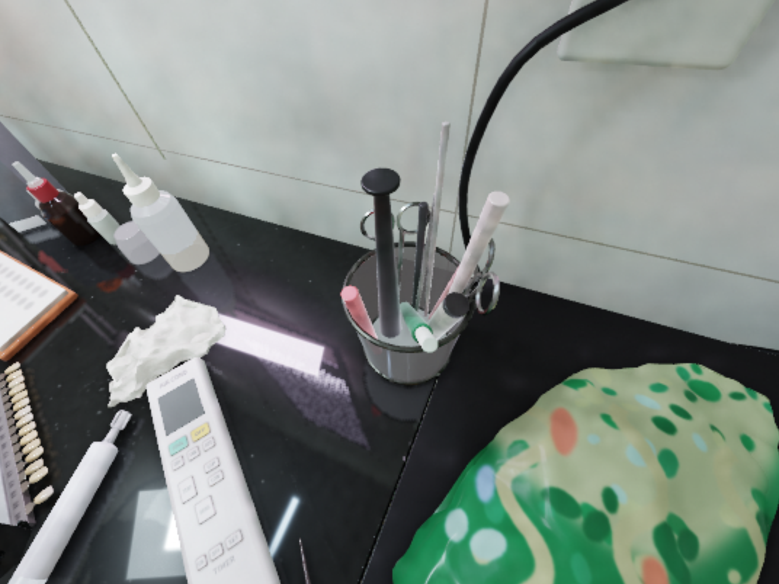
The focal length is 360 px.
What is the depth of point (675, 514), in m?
0.190
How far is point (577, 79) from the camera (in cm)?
22.0
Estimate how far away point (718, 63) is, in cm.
17.6
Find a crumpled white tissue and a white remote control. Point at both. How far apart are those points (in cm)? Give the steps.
Crumpled white tissue: at (147, 347), depth ≈ 29.3 cm
White remote control: at (220, 513), depth ≈ 22.0 cm
Gap in the image plane ≈ 12.2 cm
Depth gap = 29.3 − 22.0 = 7.3 cm
Distance = √(gap in the image plane² + depth gap²) = √(12.2² + 7.3²) = 14.2 cm
